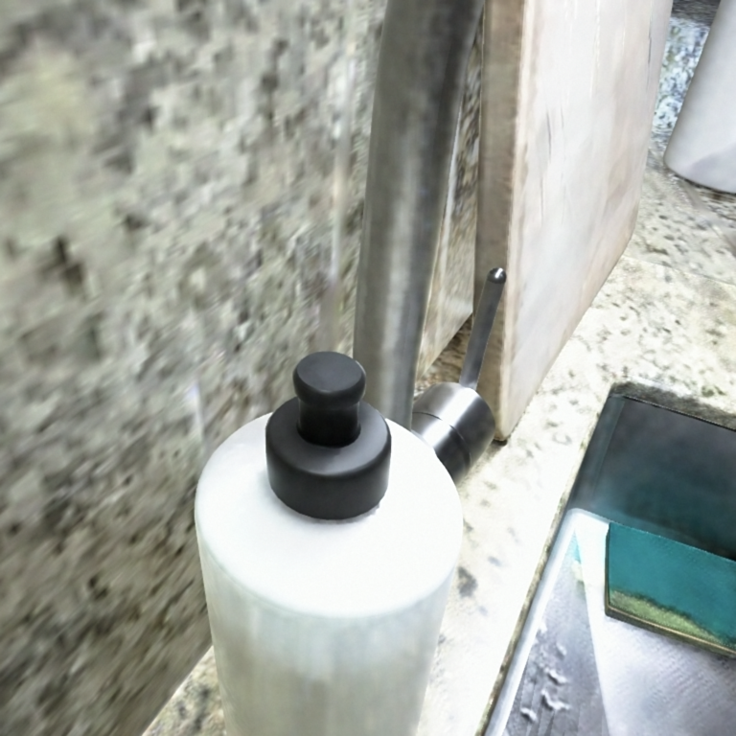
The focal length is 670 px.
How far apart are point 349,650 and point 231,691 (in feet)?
0.182

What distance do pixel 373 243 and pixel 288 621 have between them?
0.111 metres

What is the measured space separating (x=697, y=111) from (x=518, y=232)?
572 mm

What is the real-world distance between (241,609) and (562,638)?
1.365ft

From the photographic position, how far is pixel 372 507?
148 millimetres

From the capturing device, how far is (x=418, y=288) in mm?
210

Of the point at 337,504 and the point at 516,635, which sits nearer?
the point at 337,504

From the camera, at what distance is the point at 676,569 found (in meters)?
0.520

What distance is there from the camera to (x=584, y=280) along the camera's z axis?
1.685 ft

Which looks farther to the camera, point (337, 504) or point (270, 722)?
point (270, 722)

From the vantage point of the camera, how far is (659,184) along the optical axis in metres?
0.798

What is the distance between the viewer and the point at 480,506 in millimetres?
388

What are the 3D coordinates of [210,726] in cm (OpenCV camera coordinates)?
(-6.7, 15.2, 28.4)

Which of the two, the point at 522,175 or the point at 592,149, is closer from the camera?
the point at 522,175

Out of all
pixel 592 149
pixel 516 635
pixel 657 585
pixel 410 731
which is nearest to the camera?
pixel 410 731

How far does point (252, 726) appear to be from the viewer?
18.2 cm

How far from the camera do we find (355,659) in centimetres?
14.7

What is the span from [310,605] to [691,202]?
76.8 centimetres

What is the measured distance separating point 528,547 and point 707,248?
17.84 inches

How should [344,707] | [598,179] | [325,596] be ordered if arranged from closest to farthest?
[325,596] < [344,707] < [598,179]

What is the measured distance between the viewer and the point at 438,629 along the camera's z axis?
0.167m

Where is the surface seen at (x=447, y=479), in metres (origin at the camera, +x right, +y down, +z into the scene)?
(0.020, 0.028, 0.167)

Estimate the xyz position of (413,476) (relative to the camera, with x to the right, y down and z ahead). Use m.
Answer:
(0.011, 0.026, 0.163)
